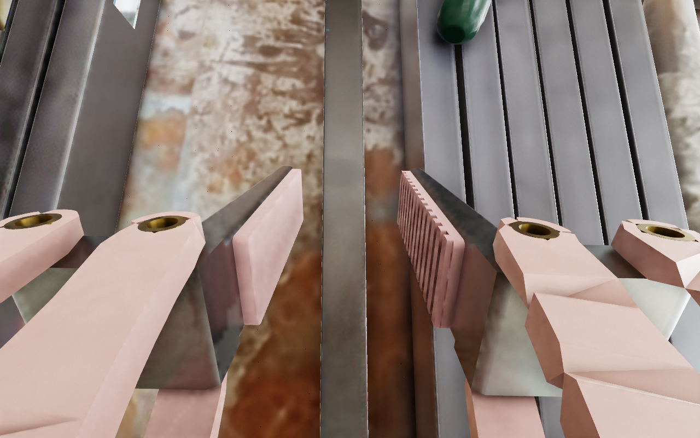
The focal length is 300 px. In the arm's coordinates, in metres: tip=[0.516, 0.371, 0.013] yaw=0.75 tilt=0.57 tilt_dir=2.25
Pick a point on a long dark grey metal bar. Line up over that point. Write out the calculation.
Long dark grey metal bar: pixel (341, 210)
Where the gripper would land: (348, 210)
Error right in the image ≈ -0.003 m
Error up in the image ≈ 0.000 m
Image right, in the arm's axes = (cos(yaw), sin(yaw)) = (cos(0.75), sin(0.75)) = (0.732, 0.682)
Image up, in the arm's axes = (-sin(yaw), cos(yaw)) = (-0.682, 0.732)
Move = error right × image right + error up × image up = -0.003 × (0.732, 0.682) + 0.000 × (-0.682, 0.732) = (-0.002, -0.002) m
New position = tip + move = (0.516, 0.371) + (-0.002, -0.002) = (0.514, 0.369) m
Length of the move = √((-0.002)² + (-0.002)²) = 0.003 m
Lined up to begin with (within 0.02 m)? 0.003 < 0.02, so yes
